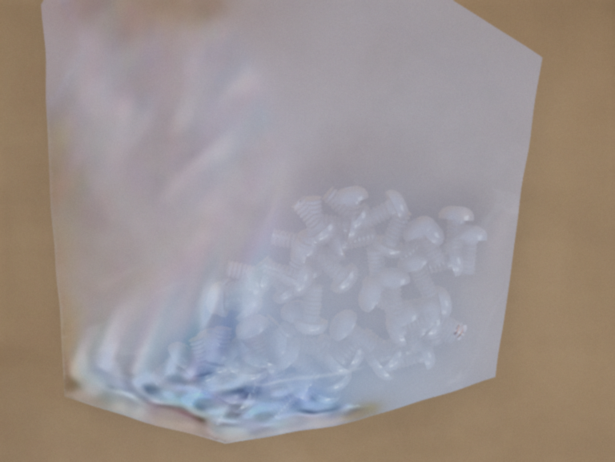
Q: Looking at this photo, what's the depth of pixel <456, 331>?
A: 10.6 centimetres
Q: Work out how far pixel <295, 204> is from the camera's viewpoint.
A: 10.2 centimetres
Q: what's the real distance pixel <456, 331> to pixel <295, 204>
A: 3.2 centimetres
